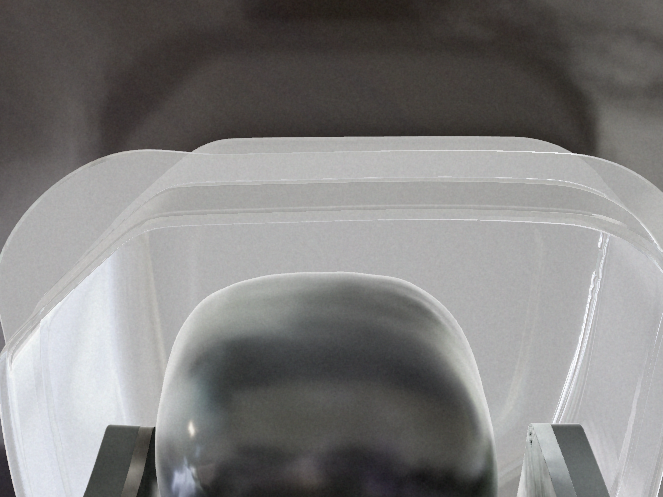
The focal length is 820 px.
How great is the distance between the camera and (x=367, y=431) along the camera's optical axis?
9.7 cm

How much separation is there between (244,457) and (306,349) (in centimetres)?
1.5

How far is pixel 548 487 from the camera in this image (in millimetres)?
114

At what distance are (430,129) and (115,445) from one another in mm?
65

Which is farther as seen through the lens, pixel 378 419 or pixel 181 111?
pixel 181 111

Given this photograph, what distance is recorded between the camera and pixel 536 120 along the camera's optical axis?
12.1 cm

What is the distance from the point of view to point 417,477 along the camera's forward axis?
0.098 metres

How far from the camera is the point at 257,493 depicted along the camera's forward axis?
3.86 inches

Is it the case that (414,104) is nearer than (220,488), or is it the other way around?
(220,488)

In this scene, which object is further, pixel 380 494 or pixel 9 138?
pixel 9 138

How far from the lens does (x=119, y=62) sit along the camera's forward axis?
0.381ft

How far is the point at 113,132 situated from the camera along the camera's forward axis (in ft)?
0.399

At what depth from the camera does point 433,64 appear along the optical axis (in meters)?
0.117

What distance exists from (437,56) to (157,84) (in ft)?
0.132

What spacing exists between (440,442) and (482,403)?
1.2cm

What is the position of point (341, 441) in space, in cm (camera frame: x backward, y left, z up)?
(-9.6, -0.1, -2.3)

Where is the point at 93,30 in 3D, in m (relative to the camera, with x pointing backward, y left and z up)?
(-0.114, 0.033, 0.030)

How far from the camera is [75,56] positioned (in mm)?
116

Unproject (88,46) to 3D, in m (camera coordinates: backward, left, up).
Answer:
(-0.115, 0.034, 0.028)

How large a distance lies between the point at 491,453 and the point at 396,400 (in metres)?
0.017
